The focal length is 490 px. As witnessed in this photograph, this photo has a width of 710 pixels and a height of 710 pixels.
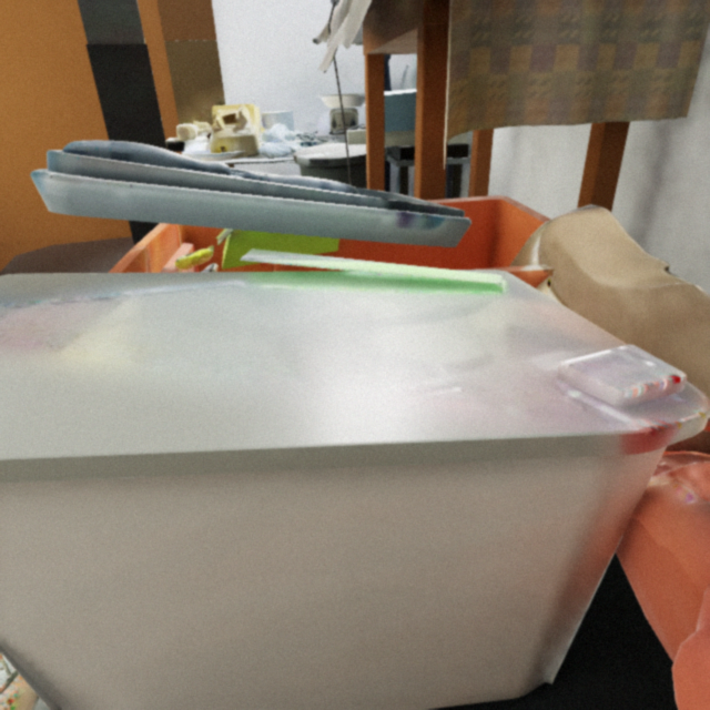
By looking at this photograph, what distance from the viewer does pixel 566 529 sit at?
0.20 metres

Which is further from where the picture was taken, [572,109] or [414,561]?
[572,109]

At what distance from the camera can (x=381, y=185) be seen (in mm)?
1094

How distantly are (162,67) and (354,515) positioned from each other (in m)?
1.68

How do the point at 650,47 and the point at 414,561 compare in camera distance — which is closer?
the point at 414,561

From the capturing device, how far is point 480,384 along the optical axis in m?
0.19

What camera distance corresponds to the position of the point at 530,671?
0.896 ft

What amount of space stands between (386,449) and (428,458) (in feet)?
0.05

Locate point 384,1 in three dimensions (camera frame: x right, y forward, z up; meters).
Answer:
(0.045, 0.765, 0.547)

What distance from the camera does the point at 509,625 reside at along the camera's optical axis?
242mm

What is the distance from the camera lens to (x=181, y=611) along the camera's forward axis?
210mm

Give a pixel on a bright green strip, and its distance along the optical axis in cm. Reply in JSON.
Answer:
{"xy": [417, 273], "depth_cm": 29.7}

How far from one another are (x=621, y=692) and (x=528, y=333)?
0.743 feet

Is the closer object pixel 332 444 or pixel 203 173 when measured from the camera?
pixel 332 444

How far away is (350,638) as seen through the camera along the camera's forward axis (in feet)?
0.77

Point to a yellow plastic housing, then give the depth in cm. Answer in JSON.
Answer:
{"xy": [232, 127], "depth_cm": 133.9}

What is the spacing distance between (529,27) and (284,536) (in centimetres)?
60.6

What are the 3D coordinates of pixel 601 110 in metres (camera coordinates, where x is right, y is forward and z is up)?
(0.301, 0.604, 0.299)

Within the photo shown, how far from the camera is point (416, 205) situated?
35.1 centimetres
